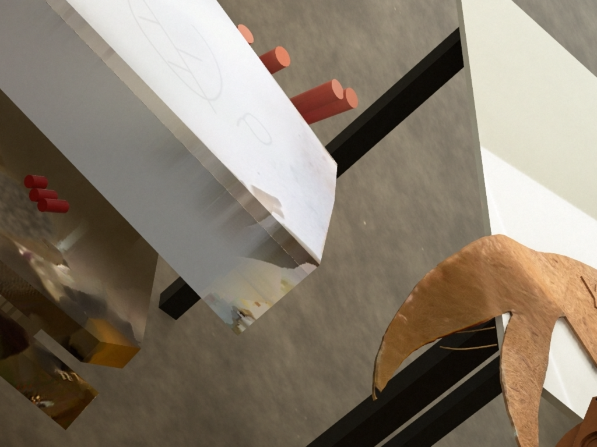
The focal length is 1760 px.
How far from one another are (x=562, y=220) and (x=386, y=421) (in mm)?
319

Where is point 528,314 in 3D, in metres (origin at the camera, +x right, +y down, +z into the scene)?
(0.233, 0.092, 1.780)

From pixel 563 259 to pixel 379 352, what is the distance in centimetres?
40.2

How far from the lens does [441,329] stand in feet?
5.517

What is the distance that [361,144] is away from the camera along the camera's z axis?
2481 mm

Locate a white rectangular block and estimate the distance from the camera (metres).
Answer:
(236, 120), 1.844 metres

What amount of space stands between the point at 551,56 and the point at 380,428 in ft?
2.327

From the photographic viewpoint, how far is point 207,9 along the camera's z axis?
197.3cm

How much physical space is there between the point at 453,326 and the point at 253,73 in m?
0.426

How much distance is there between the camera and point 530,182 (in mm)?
2049

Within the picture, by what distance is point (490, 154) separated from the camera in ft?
6.598

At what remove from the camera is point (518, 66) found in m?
2.300

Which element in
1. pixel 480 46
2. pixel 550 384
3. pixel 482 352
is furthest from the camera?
pixel 480 46

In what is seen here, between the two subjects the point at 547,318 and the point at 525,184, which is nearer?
the point at 547,318

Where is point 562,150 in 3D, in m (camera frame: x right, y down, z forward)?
(0.332, -0.092, 2.211)

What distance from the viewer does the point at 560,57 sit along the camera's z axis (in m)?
2.466

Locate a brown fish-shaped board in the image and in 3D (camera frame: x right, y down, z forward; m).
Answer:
[502,263], at (0.212, 0.042, 1.822)

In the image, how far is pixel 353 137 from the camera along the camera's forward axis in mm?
2475

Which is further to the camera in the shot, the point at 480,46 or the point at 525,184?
the point at 480,46
